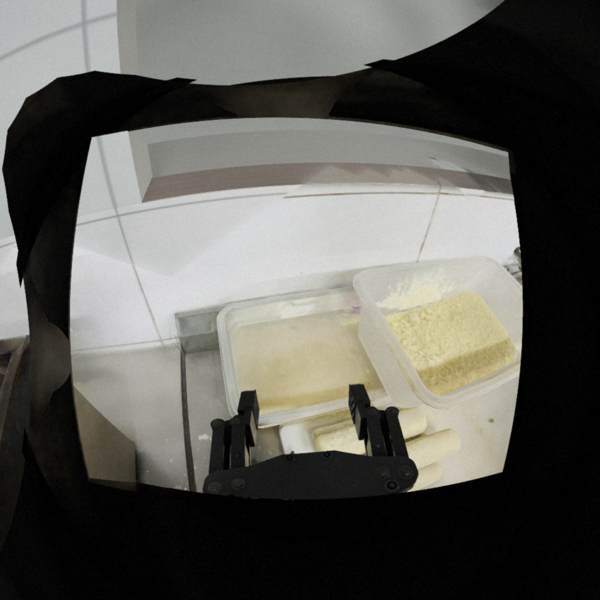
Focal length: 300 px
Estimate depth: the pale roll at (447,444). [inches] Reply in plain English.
The z-distance from the camera to the pale roll at (447,444) is 15.6 in.
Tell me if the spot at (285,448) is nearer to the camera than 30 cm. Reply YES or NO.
NO
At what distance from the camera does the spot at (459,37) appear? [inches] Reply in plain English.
The estimated depth of the spot at (459,37) from the camera is 0.4 in.
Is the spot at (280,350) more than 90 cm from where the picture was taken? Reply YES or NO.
NO
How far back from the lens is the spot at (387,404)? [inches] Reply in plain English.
The spot at (387,404) sits 21.3 in from the camera.
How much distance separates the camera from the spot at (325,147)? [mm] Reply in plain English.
Along the camera's viewing axis, the spot at (325,147) is 828 mm out.
